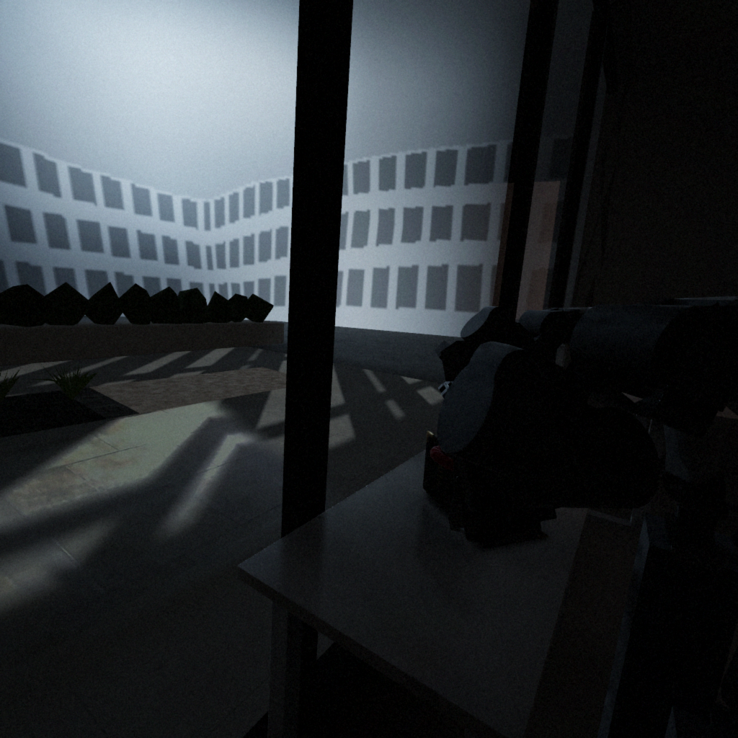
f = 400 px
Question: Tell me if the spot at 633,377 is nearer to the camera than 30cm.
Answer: Yes.

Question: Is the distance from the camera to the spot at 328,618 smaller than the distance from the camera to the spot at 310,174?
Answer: Yes.

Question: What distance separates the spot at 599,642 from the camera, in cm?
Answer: 148.2cm.

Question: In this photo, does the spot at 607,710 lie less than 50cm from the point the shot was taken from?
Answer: No.

